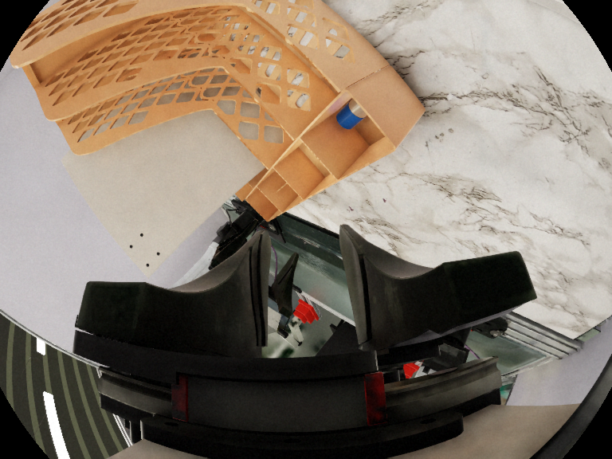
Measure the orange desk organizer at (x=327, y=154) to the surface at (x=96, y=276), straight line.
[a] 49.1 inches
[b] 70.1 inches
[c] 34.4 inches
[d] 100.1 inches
c
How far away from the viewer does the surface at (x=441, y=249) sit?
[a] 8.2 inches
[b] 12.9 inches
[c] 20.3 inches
b
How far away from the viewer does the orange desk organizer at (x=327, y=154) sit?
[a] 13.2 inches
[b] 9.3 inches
b
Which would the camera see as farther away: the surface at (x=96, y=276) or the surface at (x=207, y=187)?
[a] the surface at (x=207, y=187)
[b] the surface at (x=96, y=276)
b
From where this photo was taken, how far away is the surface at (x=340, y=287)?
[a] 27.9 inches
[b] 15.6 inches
a
